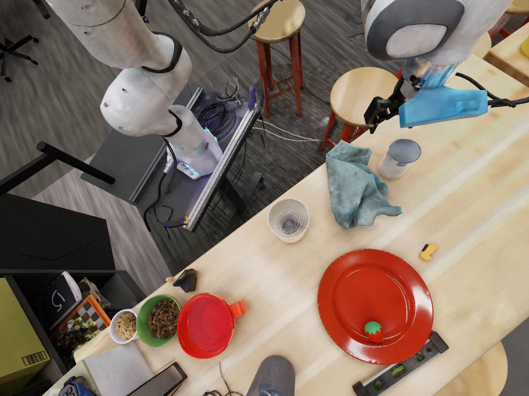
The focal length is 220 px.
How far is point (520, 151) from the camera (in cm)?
58.7
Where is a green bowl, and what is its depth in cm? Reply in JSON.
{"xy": [151, 340], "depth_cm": 55.4}
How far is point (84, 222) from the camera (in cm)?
156.8
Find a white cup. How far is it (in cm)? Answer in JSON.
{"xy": [392, 168], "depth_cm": 56.9}
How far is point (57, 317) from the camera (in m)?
1.153
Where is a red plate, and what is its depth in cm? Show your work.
Pixel: (360, 286)
Opposite edges: (337, 344), (413, 268)
Size in the image = √((413 − 337)² + (344 − 268)²) = 107 px
Physical size ≈ 25.8 cm
Distance from the camera = focal length × physical size / size in the image = 220 × 25.8 / 107 = 53.0 cm
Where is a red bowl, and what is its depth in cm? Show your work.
Pixel: (195, 325)
Opposite edges: (182, 307), (232, 336)
Size in the image = √((232 − 182)² + (336 − 307)²) = 58 px
Physical size ≈ 14.1 cm
Distance from the camera = focal length × physical size / size in the image = 220 × 14.1 / 58 = 53.5 cm
